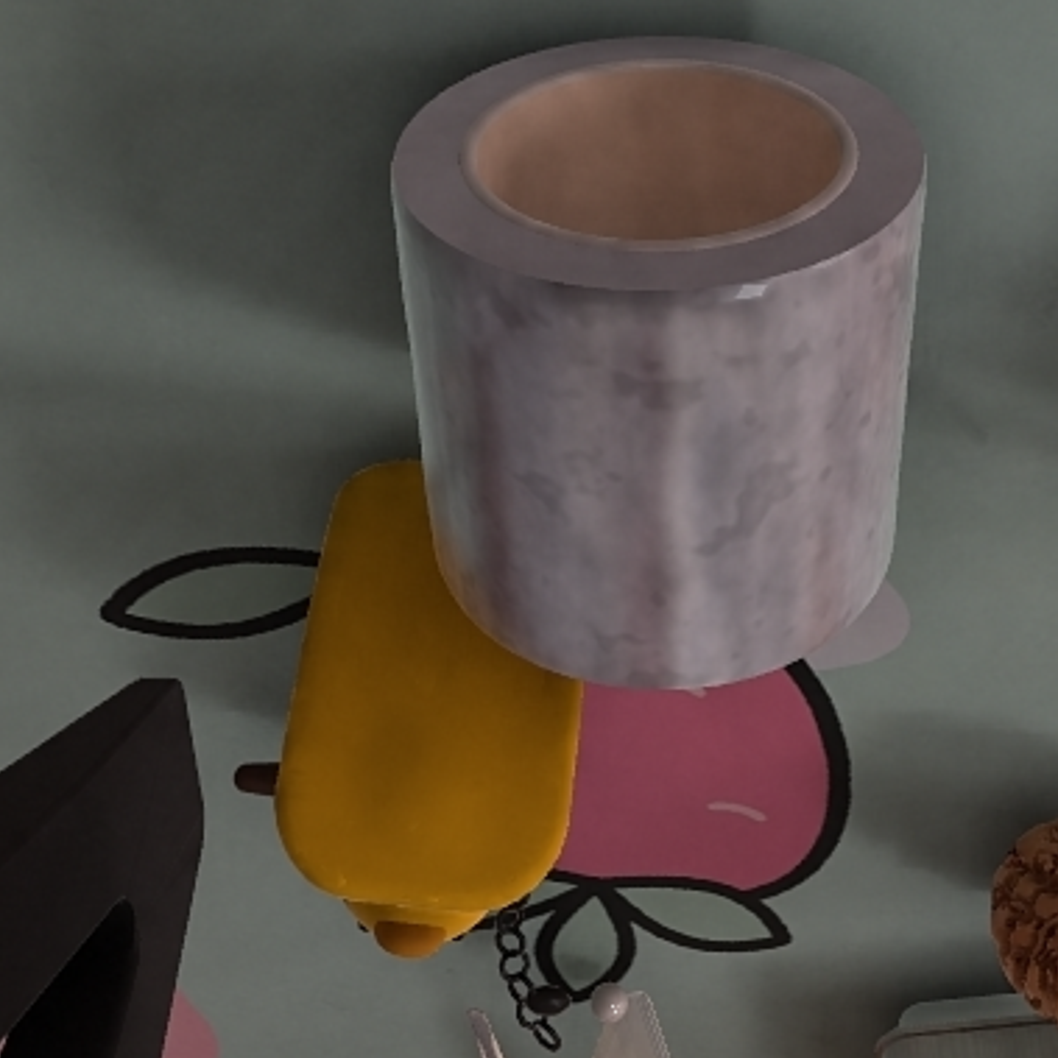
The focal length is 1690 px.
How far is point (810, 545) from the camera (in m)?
0.145
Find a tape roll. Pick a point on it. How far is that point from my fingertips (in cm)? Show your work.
Where the fingertips would meet: pixel (650, 755), depth ≈ 11.7 cm
Tape roll: pixel (674, 512), depth ≈ 13.8 cm
Forward = object depth − fingertip depth = 13.8 − 11.7 = 2.1 cm
Right of the fingertips ≈ 0.2 cm
Down from the fingertips ≈ -1.5 cm
Distance = √(forward² + right² + down²) = √(2.1² + 0.2² + (-1.5)²) = 2.6 cm
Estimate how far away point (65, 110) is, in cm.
16.9
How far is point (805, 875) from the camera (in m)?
0.236
